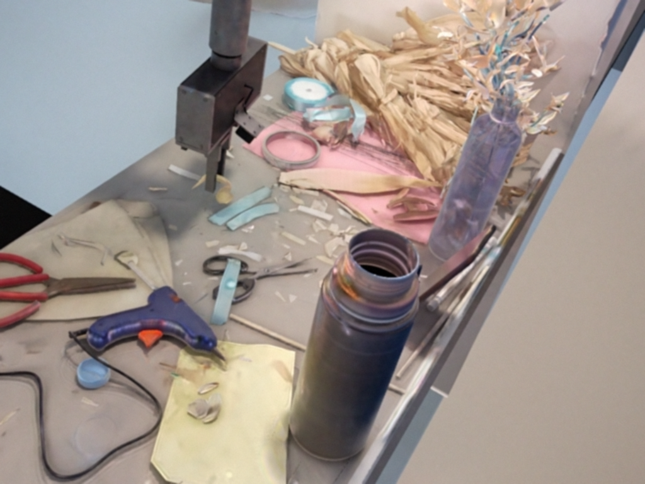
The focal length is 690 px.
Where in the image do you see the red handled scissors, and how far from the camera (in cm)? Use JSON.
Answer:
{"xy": [101, 285], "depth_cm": 79.8}

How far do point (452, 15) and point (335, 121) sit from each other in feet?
0.836

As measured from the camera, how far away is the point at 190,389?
725 mm

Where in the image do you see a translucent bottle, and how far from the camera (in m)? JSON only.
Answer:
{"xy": [474, 202], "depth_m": 0.866}

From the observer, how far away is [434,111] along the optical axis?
109.0cm

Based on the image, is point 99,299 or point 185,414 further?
point 99,299

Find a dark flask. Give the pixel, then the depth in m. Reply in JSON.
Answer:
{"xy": [380, 278], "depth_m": 0.535}

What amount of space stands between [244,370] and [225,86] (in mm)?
315

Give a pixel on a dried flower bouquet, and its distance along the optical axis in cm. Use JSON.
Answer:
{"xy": [500, 16], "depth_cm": 71.8}

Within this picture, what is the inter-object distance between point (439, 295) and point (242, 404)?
0.984ft

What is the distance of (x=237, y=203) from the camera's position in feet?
3.150

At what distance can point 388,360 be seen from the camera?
59.4 cm

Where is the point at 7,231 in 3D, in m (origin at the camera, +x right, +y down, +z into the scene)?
(-0.640, -0.021, 1.403)

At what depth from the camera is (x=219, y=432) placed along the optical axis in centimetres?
69.1

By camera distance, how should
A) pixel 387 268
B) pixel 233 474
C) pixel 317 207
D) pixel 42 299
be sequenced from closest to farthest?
pixel 387 268 < pixel 233 474 < pixel 42 299 < pixel 317 207

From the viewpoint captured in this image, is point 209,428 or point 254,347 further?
point 254,347

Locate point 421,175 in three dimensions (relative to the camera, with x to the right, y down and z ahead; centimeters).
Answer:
(15.5, -10.4, 108.1)

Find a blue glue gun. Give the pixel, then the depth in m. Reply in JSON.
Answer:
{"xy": [162, 310], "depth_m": 0.768}

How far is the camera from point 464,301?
878 mm

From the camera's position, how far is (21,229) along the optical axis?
141.4 cm

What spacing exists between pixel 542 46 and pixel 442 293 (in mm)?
492

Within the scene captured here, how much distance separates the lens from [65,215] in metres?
0.887
